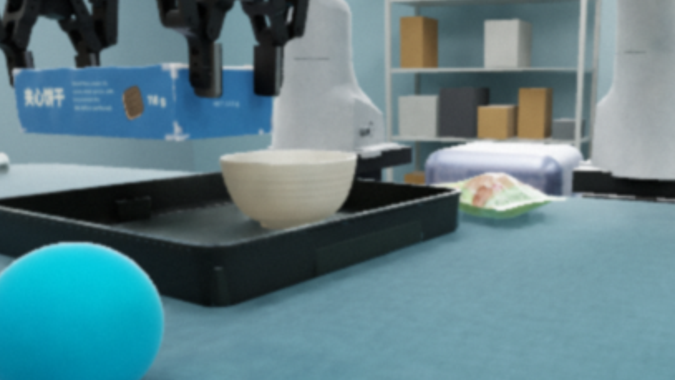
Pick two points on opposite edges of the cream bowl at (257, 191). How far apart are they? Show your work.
True size ≈ 10.2 cm
Edges: (227, 190), (349, 190)
Apparent size = 349 - 227 = 122 px
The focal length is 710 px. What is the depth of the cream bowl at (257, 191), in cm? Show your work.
Depth = focal length × true size / apparent size = 710 × 10.2 / 122 = 59.4 cm
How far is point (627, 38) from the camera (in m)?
0.807
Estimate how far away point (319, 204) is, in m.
0.591
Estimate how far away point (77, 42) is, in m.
0.667
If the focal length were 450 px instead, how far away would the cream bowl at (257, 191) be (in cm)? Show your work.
Depth = focal length × true size / apparent size = 450 × 10.2 / 122 = 37.6 cm
